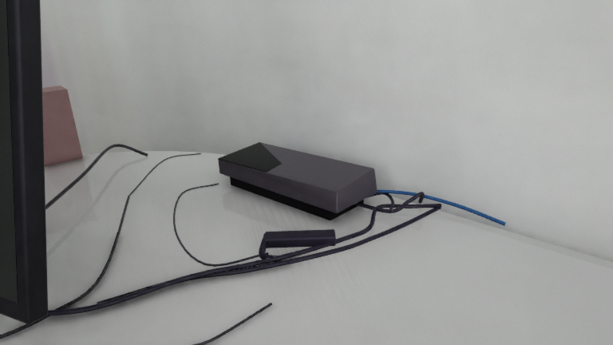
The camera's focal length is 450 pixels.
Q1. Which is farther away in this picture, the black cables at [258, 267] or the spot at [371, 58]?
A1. the spot at [371, 58]

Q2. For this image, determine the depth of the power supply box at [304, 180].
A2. 690 mm

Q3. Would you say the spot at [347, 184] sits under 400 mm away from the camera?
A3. no

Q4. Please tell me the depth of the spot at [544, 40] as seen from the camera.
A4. 541 mm

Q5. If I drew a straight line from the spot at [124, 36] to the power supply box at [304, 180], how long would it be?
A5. 789 mm

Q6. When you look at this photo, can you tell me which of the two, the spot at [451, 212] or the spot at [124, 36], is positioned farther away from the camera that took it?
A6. the spot at [124, 36]

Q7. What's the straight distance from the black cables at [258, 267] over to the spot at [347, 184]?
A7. 198 mm

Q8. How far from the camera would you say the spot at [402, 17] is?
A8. 653 mm

